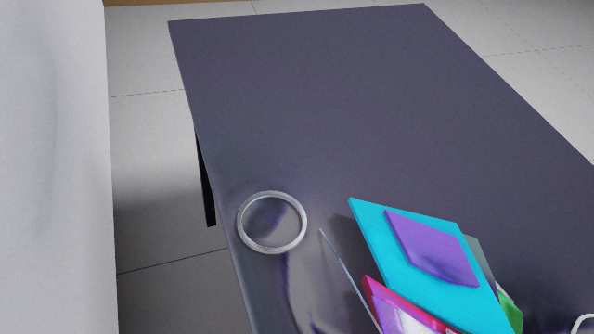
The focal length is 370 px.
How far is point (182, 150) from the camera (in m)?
1.417
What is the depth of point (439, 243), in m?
0.414
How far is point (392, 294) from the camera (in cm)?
38.1
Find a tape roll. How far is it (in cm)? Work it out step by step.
Position in the image: (295, 242)
Edges: (236, 222), (307, 222)
Apparent size = 307 − 236 = 71 px
Real size ≈ 8.6 cm
Distance = focal length × real size ÷ apparent size = 370 × 8.6 ÷ 71 = 44.8 cm
